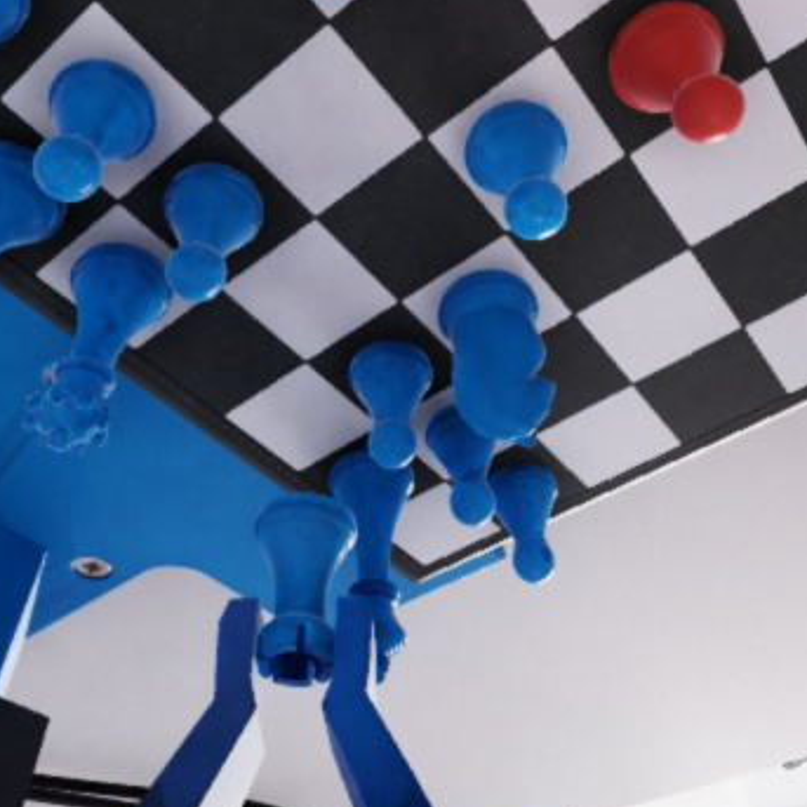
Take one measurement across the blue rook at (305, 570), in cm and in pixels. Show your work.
Physical size: about 2.8 cm
Edge pixels: (305, 492), (305, 686)
Size in pixels = 686 - 492 = 194 px
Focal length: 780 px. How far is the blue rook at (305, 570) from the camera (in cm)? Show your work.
Distance = focal length * physical size / size in pixels = 780 * 2.8 / 194 = 11.3 cm
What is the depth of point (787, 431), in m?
0.180
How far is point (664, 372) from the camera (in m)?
0.146
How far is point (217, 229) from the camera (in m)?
0.111
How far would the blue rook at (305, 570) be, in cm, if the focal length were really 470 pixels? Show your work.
Distance = focal length * physical size / size in pixels = 470 * 2.8 / 194 = 6.8 cm
